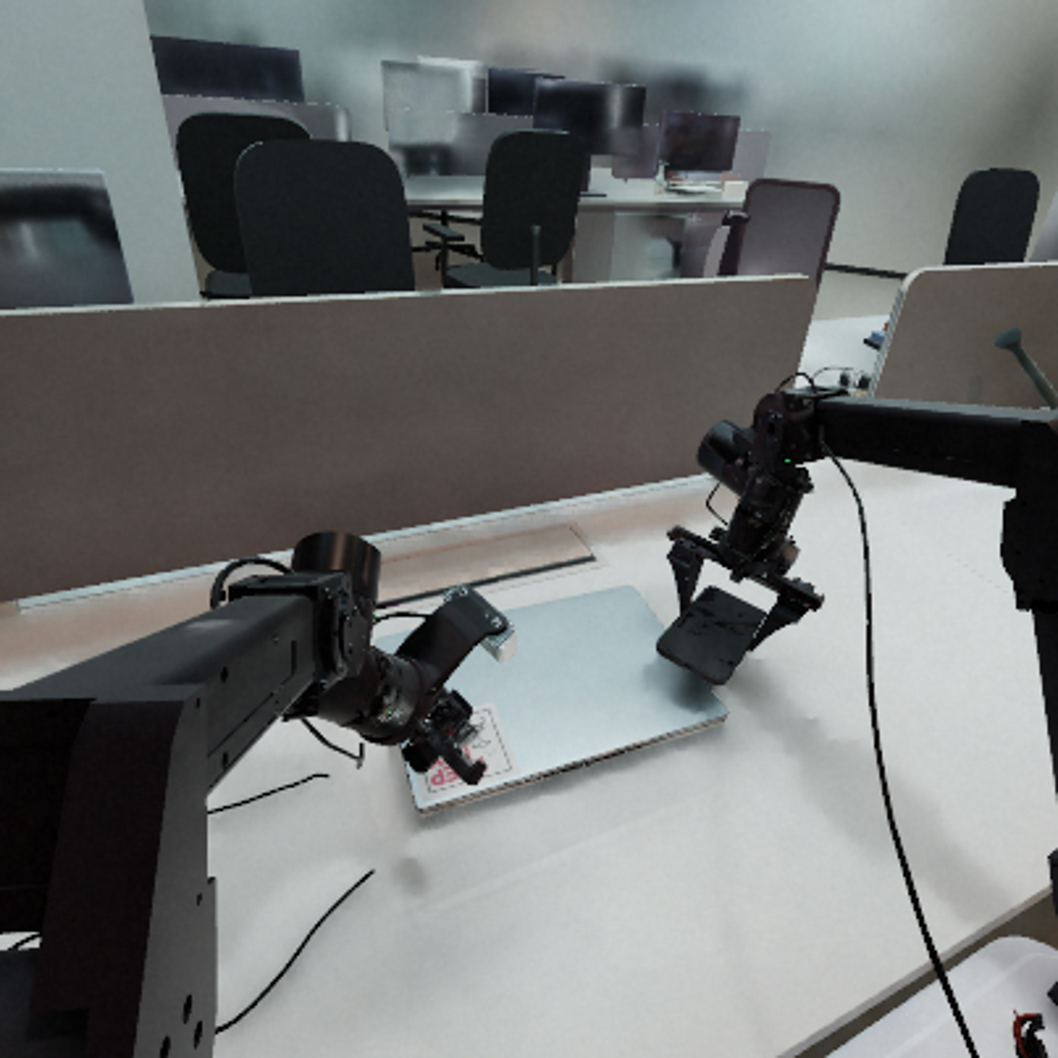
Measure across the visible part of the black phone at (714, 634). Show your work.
Real size: about 8.1 cm
Opposite edges: (680, 615), (747, 653)
Size in the image = sqrt((747 - 680)^2 + (653 - 615)^2) = 77 px
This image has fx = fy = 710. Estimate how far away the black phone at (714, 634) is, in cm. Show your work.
Distance = focal length * real size / size in the image = 710 * 8.1 / 77 = 74.7 cm
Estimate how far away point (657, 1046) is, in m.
0.494
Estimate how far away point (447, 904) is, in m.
0.566
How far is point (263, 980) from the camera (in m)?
0.510
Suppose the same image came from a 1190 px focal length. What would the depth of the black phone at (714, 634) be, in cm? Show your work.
Distance = focal length * real size / size in the image = 1190 * 8.1 / 77 = 125.2 cm
